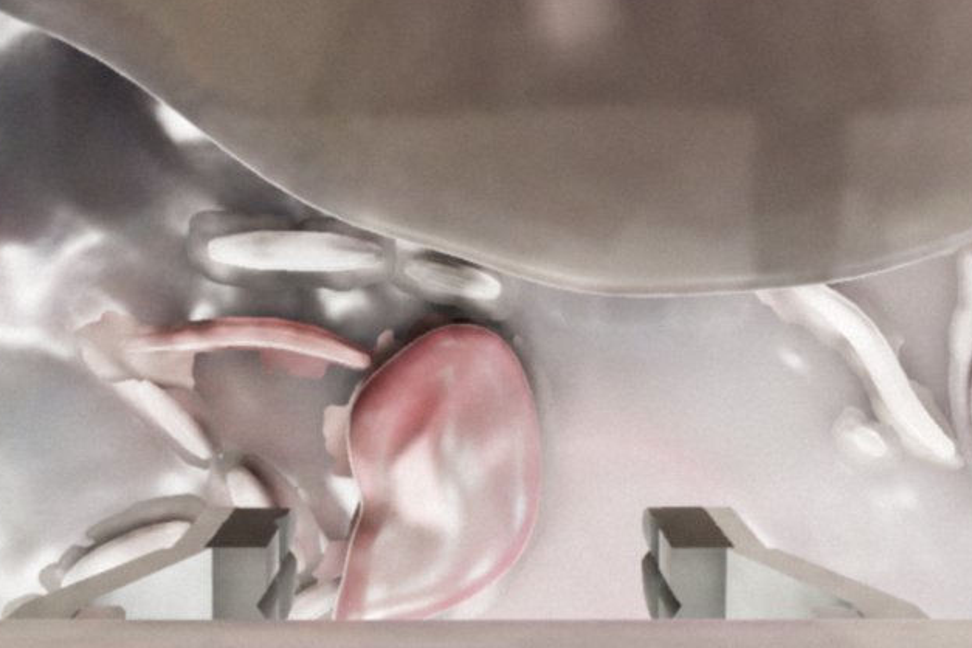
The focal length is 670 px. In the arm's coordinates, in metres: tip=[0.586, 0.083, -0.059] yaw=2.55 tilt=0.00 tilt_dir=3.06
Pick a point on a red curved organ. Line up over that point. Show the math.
Red curved organ: at (476, 430)
Spot straight below the gripper: (470, 473)
Offset right in the image ≈ 0.002 m
Offset up in the image ≈ 0.010 m
Image right, in the arm's axes = (cos(yaw), sin(yaw)) = (cos(2.55), sin(2.55)) = (-0.830, 0.558)
Image up, in the arm's axes = (-sin(yaw), cos(yaw)) = (-0.558, -0.830)
Move = offset right · image right + offset up · image up = 0.002 · (-0.830, 0.558) + 0.010 · (-0.558, -0.830) = (-0.007, -0.007) m
Target = tip + move = (0.586, 0.083) + (-0.007, -0.007) = (0.579, 0.076) m
Length of the move = √((-0.007)² + (-0.007)²) = 0.010 m
Lined up already (within 0.02 m)? 0.010 < 0.02, so yes
